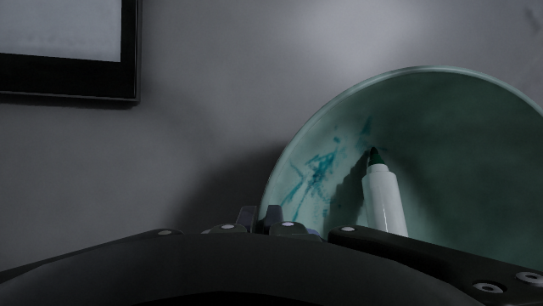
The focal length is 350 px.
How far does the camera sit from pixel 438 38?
25.0 cm

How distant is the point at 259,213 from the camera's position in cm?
13.5

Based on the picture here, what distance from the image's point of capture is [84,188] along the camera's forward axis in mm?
211

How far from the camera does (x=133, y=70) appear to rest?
198 millimetres

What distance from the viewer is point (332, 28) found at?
236mm

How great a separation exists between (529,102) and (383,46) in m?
0.11

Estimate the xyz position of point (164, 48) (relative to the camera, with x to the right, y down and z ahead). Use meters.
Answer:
(-0.066, -0.065, 0.216)

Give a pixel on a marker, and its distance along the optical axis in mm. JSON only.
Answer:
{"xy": [376, 193], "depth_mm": 181}

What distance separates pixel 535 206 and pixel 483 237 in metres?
0.03

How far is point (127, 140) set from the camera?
0.705 ft

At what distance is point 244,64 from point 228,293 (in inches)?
8.20

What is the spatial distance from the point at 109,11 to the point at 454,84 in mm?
183

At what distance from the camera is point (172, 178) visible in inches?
8.69

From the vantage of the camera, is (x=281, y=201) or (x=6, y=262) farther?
(x=6, y=262)

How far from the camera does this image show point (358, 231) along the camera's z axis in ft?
0.34

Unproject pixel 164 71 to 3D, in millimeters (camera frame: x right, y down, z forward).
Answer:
(-66, -50, 217)

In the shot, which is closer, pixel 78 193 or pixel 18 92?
pixel 18 92
